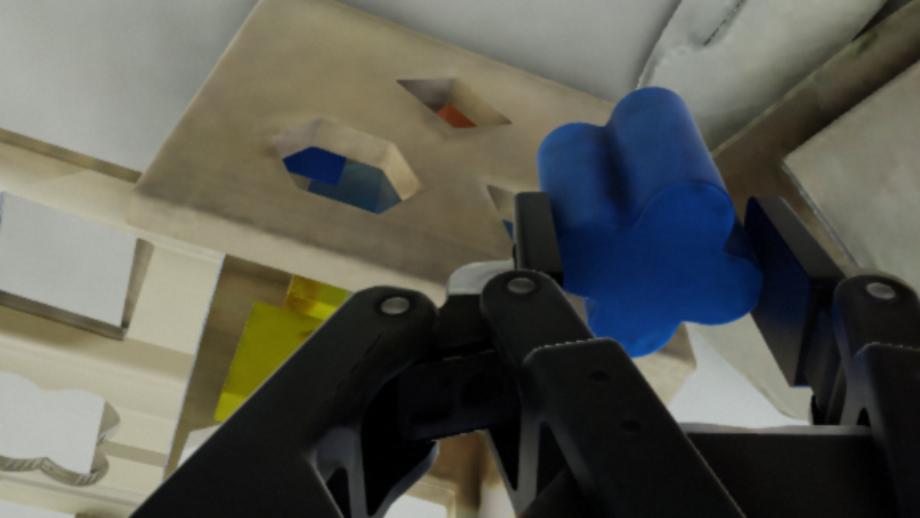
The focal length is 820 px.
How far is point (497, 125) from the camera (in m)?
0.266
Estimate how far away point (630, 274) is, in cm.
15.6
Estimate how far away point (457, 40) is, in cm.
30.6
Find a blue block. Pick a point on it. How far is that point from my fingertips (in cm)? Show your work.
Where the fingertips would meet: pixel (643, 232), depth ≈ 17.1 cm
Blue block: pixel (666, 203), depth ≈ 14.7 cm
Ahead = object depth - fingertip depth = 14.7 - 17.1 = -2.4 cm
Right of the fingertips ≈ 0.0 cm
Down from the fingertips ≈ -0.6 cm
Distance = √(ahead² + right² + down²) = √((-2.4)² + 0.0² + (-0.6)²) = 2.5 cm
